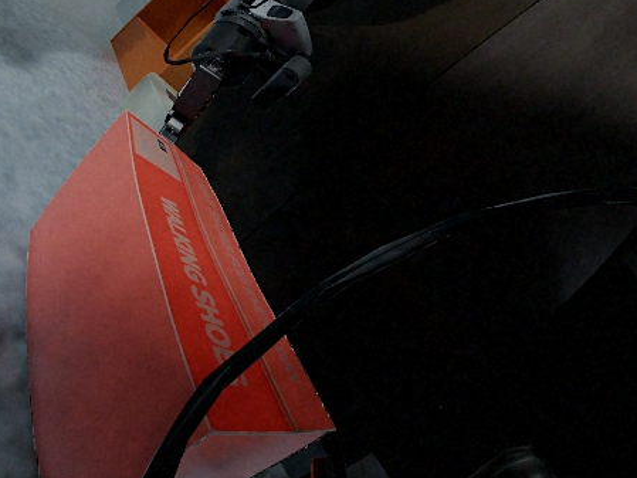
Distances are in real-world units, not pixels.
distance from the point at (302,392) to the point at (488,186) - 31.0 cm
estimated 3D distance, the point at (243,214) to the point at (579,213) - 42.3 cm
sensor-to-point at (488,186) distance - 39.4 cm
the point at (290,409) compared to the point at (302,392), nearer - The point at (290,409)
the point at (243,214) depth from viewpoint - 51.7 cm
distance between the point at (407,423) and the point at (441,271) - 16.3 cm
